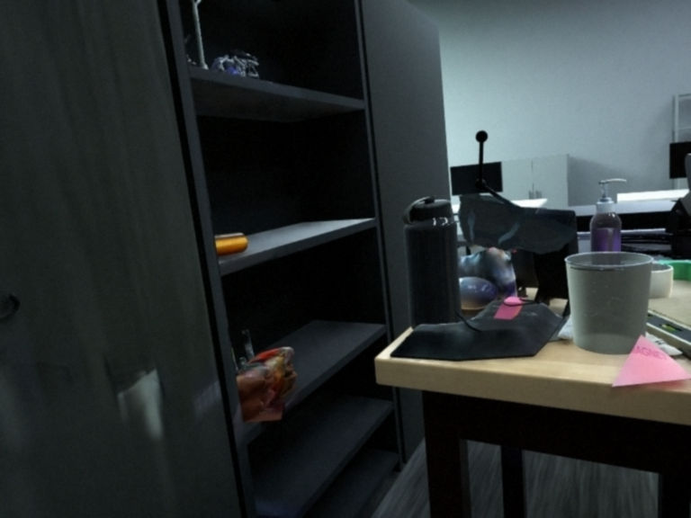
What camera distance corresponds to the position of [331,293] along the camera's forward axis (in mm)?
2017

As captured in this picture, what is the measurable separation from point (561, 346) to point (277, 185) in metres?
1.394

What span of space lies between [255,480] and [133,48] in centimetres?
128.3

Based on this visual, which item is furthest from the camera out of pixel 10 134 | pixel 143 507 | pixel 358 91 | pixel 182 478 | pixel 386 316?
pixel 386 316

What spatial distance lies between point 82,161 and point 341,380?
1.495 meters

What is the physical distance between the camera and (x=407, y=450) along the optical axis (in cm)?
208.4

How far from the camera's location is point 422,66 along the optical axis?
7.546ft

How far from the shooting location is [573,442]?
1.955 ft

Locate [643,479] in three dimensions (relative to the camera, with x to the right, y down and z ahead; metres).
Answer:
(1.128, 0.836, 1.817)

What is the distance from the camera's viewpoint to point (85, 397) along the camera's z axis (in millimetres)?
834

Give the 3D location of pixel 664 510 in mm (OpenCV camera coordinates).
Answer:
(876, 691, 1320)

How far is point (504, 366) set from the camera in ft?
2.020

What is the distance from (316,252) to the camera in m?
2.014

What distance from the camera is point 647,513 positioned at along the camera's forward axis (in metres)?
1.652

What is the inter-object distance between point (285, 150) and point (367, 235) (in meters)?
0.473

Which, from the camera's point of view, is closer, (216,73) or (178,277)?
(178,277)

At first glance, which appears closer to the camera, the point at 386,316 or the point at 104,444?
the point at 104,444
